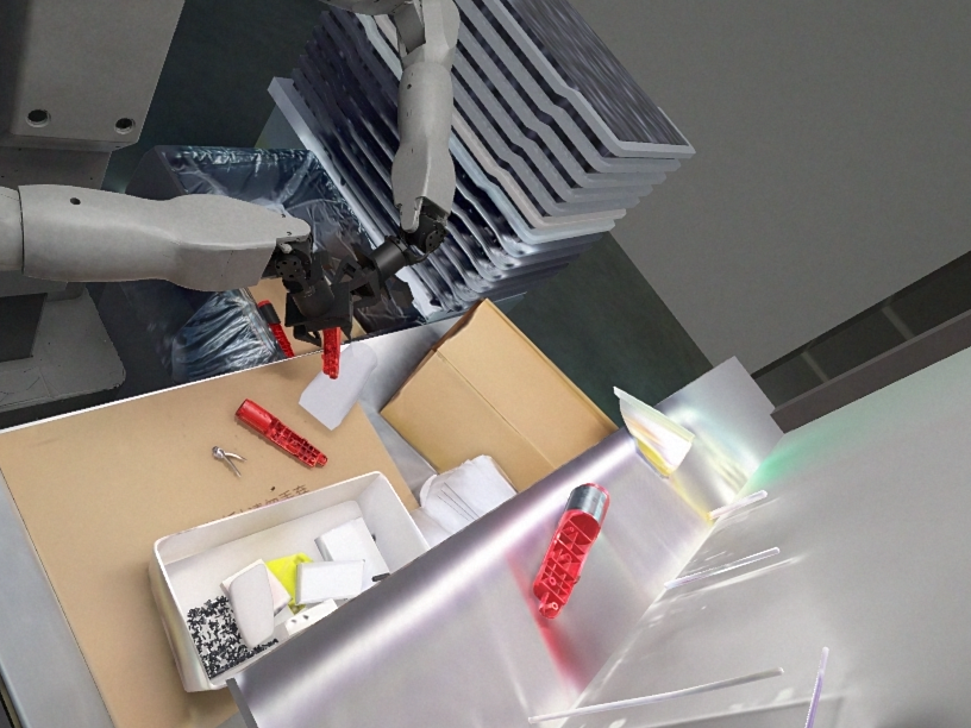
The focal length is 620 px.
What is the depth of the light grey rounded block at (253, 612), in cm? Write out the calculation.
True span ≈ 9.1 cm
Edge pixels: (245, 571), (260, 642)
Apparent span = √((260 − 245)² + (642 − 571)²) = 73 px
Distance from the camera = focal length × true span / apparent span = 620 × 9.1 / 73 = 77.3 cm
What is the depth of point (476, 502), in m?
1.07
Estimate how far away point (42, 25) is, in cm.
75.2
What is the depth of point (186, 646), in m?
0.71
